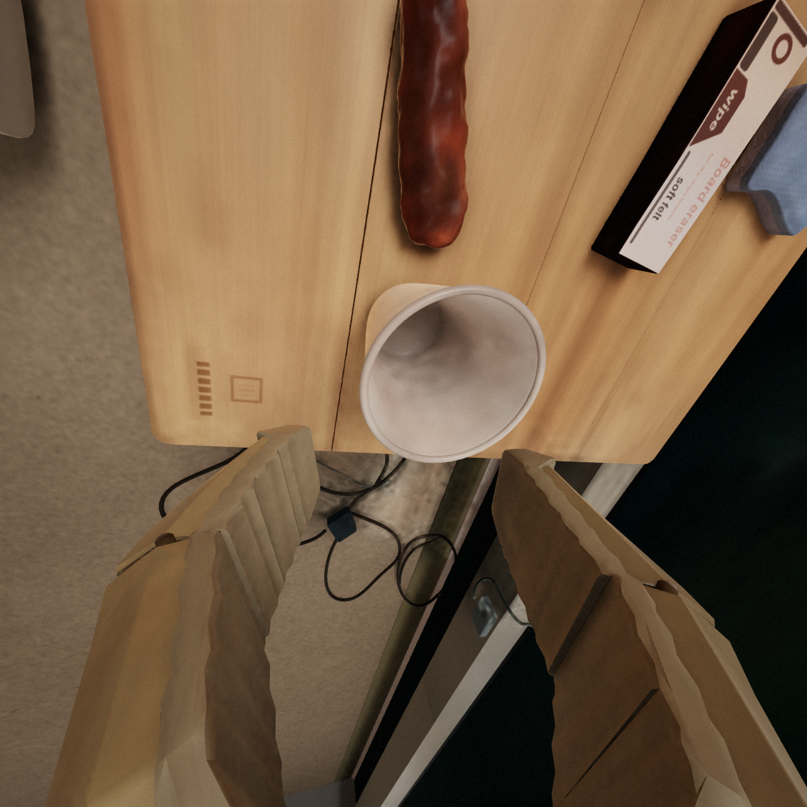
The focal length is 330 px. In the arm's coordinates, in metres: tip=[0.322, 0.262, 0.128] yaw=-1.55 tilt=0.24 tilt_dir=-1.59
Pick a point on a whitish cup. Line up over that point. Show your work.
Whitish cup: pixel (424, 409)
Where the gripper would land: (369, 358)
Error right in the picture: about 0.039 m
Error up in the picture: about -0.048 m
Picture right, in the arm's axes = (cos(yaw), sin(yaw)) = (cos(-1.55), sin(-1.55)) = (0.021, -1.000)
Picture up, in the arm's axes = (-sin(yaw), cos(yaw)) = (1.000, 0.021)
Move = error right * picture right + error up * picture up = 0.039 * (0.021, -1.000) + (-0.048) * (1.000, 0.021) = (-0.047, -0.040) m
Goal = tip + move = (0.322, 0.262) + (-0.047, -0.040) = (0.275, 0.222) m
Length of the move = sqrt((-0.047)^2 + (-0.040)^2) = 0.062 m
Lined up to begin with (within 0.02 m)? 0.062 >= 0.02, so no
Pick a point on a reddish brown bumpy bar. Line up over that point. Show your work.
Reddish brown bumpy bar: pixel (438, 125)
Where the gripper would land: (369, 358)
Error right in the picture: about 0.054 m
Error up in the picture: about 0.117 m
Picture right, in the arm's axes = (cos(yaw), sin(yaw)) = (cos(-1.55), sin(-1.55)) = (0.021, -1.000)
Picture up, in the arm's axes = (-sin(yaw), cos(yaw)) = (1.000, 0.021)
Move = error right * picture right + error up * picture up = 0.054 * (0.021, -1.000) + 0.117 * (1.000, 0.021) = (0.118, -0.052) m
Goal = tip + move = (0.322, 0.262) + (0.118, -0.052) = (0.440, 0.210) m
Length of the move = sqrt(0.118^2 + (-0.052)^2) = 0.129 m
Lined up to begin with (within 0.02 m)? 0.129 >= 0.02, so no
